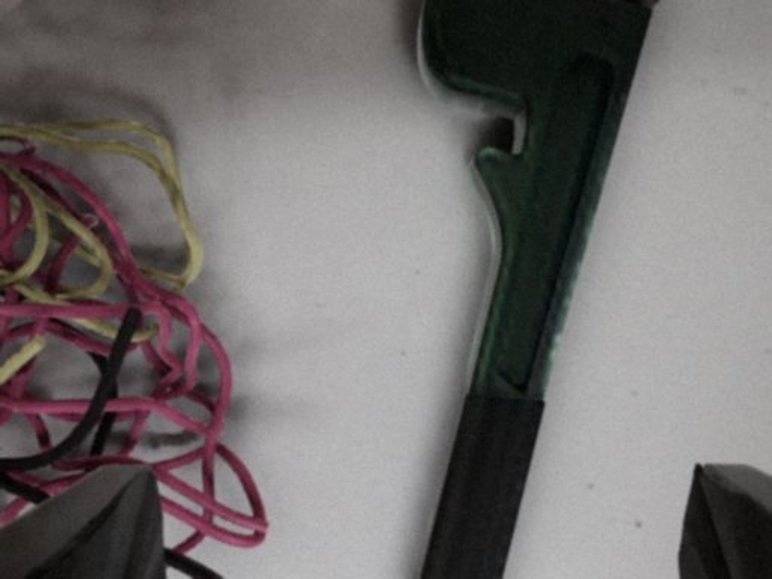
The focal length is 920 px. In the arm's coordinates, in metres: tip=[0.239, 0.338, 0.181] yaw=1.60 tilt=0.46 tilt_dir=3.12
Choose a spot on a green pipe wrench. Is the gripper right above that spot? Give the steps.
Green pipe wrench: at (563, 58)
Going straight down, the gripper lands at: (382, 388)
Error right in the picture ~ 0.049 m
Error up in the picture ~ 0.092 m
Picture right, in the arm's axes = (cos(yaw), sin(yaw)) = (cos(1.60), sin(1.60)) = (-0.029, 1.000)
Picture up, in the arm's axes = (-sin(yaw), cos(yaw)) = (-1.000, -0.029)
Move = error right * picture right + error up * picture up = 0.049 * (-0.029, 1.000) + 0.092 * (-1.000, -0.029) = (-0.093, 0.046) m
Goal = tip + move = (0.239, 0.338) + (-0.093, 0.046) = (0.146, 0.384) m
Length of the move = sqrt((-0.093)**2 + 0.046**2) = 0.104 m
Lined up (within 0.02 m)? 0.104 >= 0.02, so no
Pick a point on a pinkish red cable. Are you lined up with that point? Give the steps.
Pinkish red cable: at (44, 186)
Going straight down, the gripper lands at: (382, 388)
Error right in the picture ~ -0.089 m
Error up in the picture ~ 0.055 m
Picture right, in the arm's axes = (cos(yaw), sin(yaw)) = (cos(1.60), sin(1.60)) = (-0.029, 1.000)
Picture up, in the arm's axes = (-sin(yaw), cos(yaw)) = (-1.000, -0.029)
Move = error right * picture right + error up * picture up = -0.089 * (-0.029, 1.000) + 0.055 * (-1.000, -0.029) = (-0.052, -0.091) m
Goal = tip + move = (0.239, 0.338) + (-0.052, -0.091) = (0.187, 0.247) m
Length of the move = sqrt((-0.052)**2 + (-0.091)**2) = 0.105 m
Lined up (within 0.02 m)? 0.105 >= 0.02, so no
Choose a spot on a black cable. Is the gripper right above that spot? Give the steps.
Black cable: at (62, 451)
Going straight down, the gripper lands at: (382, 388)
Error right in the picture ~ -0.075 m
Error up in the picture ~ -0.010 m
Picture right, in the arm's axes = (cos(yaw), sin(yaw)) = (cos(1.60), sin(1.60)) = (-0.029, 1.000)
Picture up, in the arm's axes = (-sin(yaw), cos(yaw)) = (-1.000, -0.029)
Move = error right * picture right + error up * picture up = -0.075 * (-0.029, 1.000) + (-0.010) * (-1.000, -0.029) = (0.012, -0.075) m
Goal = tip + move = (0.239, 0.338) + (0.012, -0.075) = (0.251, 0.263) m
Length of the move = sqrt(0.012**2 + (-0.075)**2) = 0.076 m
Lined up (within 0.02 m)? 0.076 >= 0.02, so no
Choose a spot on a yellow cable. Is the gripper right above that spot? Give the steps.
Yellow cable: at (172, 192)
Going straight down, the gripper lands at: (382, 388)
Error right in the picture ~ -0.050 m
Error up in the picture ~ 0.049 m
Picture right, in the arm's axes = (cos(yaw), sin(yaw)) = (cos(1.60), sin(1.60)) = (-0.029, 1.000)
Picture up, in the arm's axes = (-sin(yaw), cos(yaw)) = (-1.000, -0.029)
Move = error right * picture right + error up * picture up = -0.050 * (-0.029, 1.000) + 0.049 * (-1.000, -0.029) = (-0.048, -0.051) m
Goal = tip + move = (0.239, 0.338) + (-0.048, -0.051) = (0.191, 0.287) m
Length of the move = sqrt((-0.048)**2 + (-0.051)**2) = 0.070 m
Lined up (within 0.02 m)? 0.070 >= 0.02, so no
